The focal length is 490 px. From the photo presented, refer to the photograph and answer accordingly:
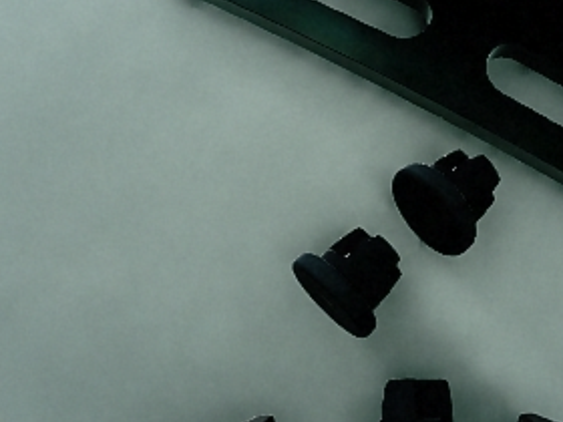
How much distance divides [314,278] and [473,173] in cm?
3.3

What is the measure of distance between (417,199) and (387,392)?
36 millimetres

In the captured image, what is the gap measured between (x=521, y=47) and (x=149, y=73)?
83mm

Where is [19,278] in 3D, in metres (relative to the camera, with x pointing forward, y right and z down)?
(0.112, -0.068, 0.018)

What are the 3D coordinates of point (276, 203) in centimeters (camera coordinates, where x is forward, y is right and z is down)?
(10.0, -0.1, -0.1)

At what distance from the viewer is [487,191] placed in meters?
0.079

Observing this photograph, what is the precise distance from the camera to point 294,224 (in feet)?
0.324

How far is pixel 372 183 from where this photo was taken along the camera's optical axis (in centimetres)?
9.6

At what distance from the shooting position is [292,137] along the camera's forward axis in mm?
101

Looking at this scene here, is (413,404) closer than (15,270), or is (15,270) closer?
(413,404)

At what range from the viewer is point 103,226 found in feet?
0.355

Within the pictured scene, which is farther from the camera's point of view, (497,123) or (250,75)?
(250,75)

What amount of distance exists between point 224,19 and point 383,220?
5.9 cm

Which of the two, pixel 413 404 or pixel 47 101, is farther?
pixel 47 101

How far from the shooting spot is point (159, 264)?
104mm

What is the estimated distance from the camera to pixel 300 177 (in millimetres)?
99

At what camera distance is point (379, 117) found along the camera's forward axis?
97 mm
